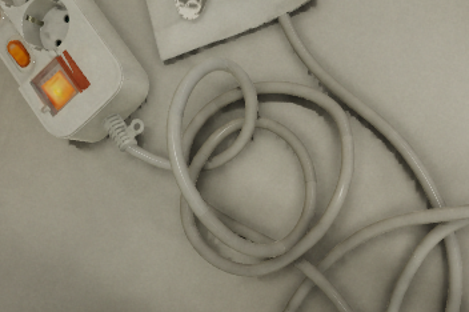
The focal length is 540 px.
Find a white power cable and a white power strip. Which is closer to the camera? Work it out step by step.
White power cable: pixel (451, 222), depth: about 31.6 cm
White power strip: pixel (45, 52), depth: about 37.5 cm
Comparison: 31.6 < 37.5
Closer: white power cable
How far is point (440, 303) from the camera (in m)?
0.351
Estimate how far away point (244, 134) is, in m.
0.369
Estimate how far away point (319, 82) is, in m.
0.369
